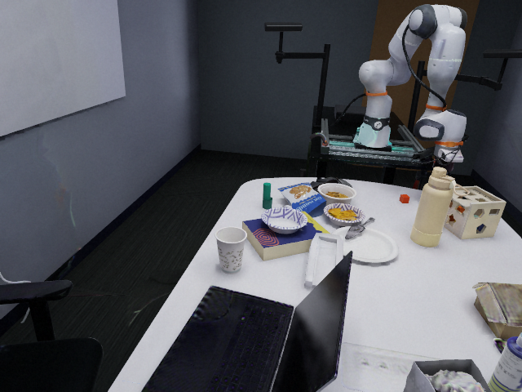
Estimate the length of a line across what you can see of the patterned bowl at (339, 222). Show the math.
True size ~ 14.6 cm
Endpoints: (326, 215), (365, 215)
Size in pixels = 365 - 326 = 39 px
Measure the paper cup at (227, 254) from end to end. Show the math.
True size ~ 13.3 cm
Endpoints: (224, 272), (232, 226)
Size in pixels = sqrt((232 - 224)**2 + (272 - 226)**2) = 47 px
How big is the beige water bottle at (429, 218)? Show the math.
True size ~ 20.7 cm
Endpoints: (422, 245), (439, 187)
Size in pixels = sqrt((439 - 422)**2 + (245 - 187)**2) = 60 px
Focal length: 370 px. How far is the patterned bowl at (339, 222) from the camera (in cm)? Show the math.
Depth = focal length * true size / size in pixels = 370 * 14.6 / 39 = 138.5 cm
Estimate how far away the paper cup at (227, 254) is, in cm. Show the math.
Depth = focal length * true size / size in pixels = 370 * 13.3 / 47 = 104.7 cm
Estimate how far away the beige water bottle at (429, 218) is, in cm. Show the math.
Depth = focal length * true size / size in pixels = 370 * 20.7 / 60 = 127.7 cm
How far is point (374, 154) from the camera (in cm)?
175.8
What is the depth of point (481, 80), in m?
1.840
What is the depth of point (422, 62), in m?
2.036
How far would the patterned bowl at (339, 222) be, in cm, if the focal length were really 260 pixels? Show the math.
Depth = focal length * true size / size in pixels = 260 * 14.6 / 39 = 97.3 cm
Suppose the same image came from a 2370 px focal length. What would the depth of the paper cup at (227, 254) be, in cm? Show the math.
Depth = focal length * true size / size in pixels = 2370 * 13.3 / 47 = 670.7 cm
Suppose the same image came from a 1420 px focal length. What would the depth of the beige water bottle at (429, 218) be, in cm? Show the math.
Depth = focal length * true size / size in pixels = 1420 * 20.7 / 60 = 489.9 cm
